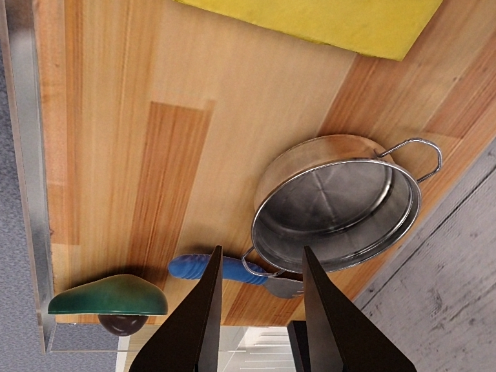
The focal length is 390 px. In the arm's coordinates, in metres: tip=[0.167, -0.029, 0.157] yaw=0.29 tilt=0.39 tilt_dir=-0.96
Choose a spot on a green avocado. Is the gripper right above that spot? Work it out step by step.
Green avocado: pixel (117, 306)
Spot straight below the gripper: (246, 172)
Error right in the picture ~ -0.085 m
Error up in the picture ~ -0.068 m
Picture right, in the arm's axes = (cos(yaw), sin(yaw)) = (cos(0.29), sin(0.29)) = (0.958, 0.286)
Picture up, in the arm's axes = (-sin(yaw), cos(yaw)) = (-0.286, 0.958)
Move = error right * picture right + error up * picture up = -0.085 * (0.958, 0.286) + (-0.068) * (-0.286, 0.958) = (-0.062, -0.089) m
Goal = tip + move = (0.167, -0.029) + (-0.062, -0.089) = (0.105, -0.118) m
Distance to move = sqrt((-0.062)**2 + (-0.089)**2) = 0.108 m
Lined up (within 0.02 m)? 0.108 >= 0.02, so no
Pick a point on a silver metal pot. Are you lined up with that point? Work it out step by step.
Silver metal pot: pixel (345, 203)
Spot straight below the gripper: (246, 172)
Error right in the picture ~ 0.066 m
Error up in the picture ~ -0.034 m
Picture right, in the arm's axes = (cos(yaw), sin(yaw)) = (cos(0.29), sin(0.29)) = (0.958, 0.286)
Picture up, in the arm's axes = (-sin(yaw), cos(yaw)) = (-0.286, 0.958)
Move = error right * picture right + error up * picture up = 0.066 * (0.958, 0.286) + (-0.034) * (-0.286, 0.958) = (0.073, -0.014) m
Goal = tip + move = (0.167, -0.029) + (0.073, -0.014) = (0.240, -0.043) m
Distance to move = sqrt(0.073**2 + (-0.014)**2) = 0.074 m
Lined up (within 0.02 m)? 0.074 >= 0.02, so no
